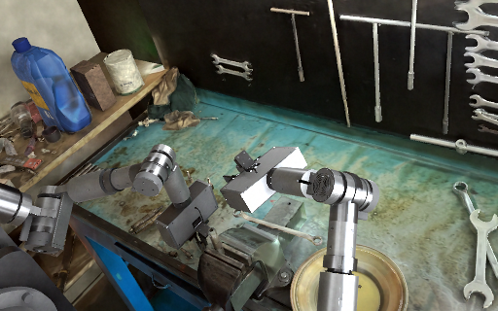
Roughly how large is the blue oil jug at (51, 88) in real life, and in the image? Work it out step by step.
True span: about 32.5 cm
Edges: (21, 37), (77, 131)
Span in the image = sqrt((77 - 21)^2 + (131 - 37)^2) = 109 px
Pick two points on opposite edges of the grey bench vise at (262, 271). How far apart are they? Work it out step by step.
True span: about 18.5 cm
Edges: (242, 225), (277, 303)
Span in the image = sqrt((277 - 242)^2 + (303 - 225)^2) = 85 px
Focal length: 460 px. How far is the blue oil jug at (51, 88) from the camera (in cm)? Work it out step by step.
Distance from the camera = focal length * true span / span in the image = 460 * 32.5 / 109 = 137.2 cm
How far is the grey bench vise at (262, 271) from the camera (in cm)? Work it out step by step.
Distance from the camera = focal length * true span / span in the image = 460 * 18.5 / 85 = 100.1 cm
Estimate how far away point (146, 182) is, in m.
0.90
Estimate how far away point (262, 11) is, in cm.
125.8
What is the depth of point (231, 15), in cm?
133.4
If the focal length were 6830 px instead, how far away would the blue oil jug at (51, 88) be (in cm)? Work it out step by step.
Distance from the camera = focal length * true span / span in the image = 6830 * 32.5 / 109 = 2036.5 cm
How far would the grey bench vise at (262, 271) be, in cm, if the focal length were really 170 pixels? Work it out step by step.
Distance from the camera = focal length * true span / span in the image = 170 * 18.5 / 85 = 37.0 cm
